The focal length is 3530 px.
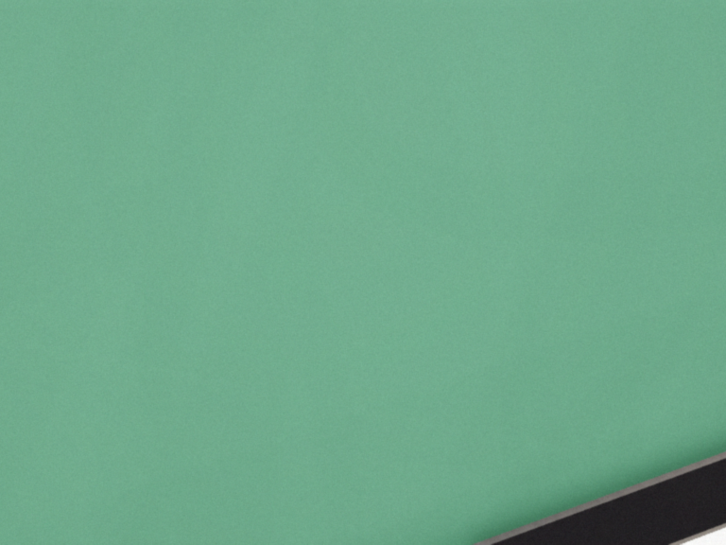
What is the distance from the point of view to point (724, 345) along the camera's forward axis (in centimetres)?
75.0

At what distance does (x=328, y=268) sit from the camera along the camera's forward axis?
0.710 m

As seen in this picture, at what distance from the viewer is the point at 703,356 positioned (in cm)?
74.8

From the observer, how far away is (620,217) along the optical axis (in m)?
0.736

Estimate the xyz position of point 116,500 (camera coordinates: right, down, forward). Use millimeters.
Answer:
(-49, 45, 697)

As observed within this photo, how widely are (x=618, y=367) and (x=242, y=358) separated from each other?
0.086m

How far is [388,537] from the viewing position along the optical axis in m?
0.723

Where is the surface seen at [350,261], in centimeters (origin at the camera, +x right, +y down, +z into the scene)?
(-0.3, -0.2, 71.1)

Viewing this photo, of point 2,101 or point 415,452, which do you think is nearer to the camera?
point 2,101

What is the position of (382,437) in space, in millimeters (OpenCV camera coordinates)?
(4, 34, 719)

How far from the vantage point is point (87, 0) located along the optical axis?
682 mm

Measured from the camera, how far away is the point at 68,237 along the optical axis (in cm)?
68.6

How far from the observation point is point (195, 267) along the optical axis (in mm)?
698

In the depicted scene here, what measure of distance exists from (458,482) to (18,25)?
0.135m

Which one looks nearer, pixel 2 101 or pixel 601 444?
pixel 2 101

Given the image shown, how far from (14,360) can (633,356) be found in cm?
13.7

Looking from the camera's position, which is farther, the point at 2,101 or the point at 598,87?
the point at 598,87

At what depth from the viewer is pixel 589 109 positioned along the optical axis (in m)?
0.730

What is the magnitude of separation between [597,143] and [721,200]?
0.033 meters
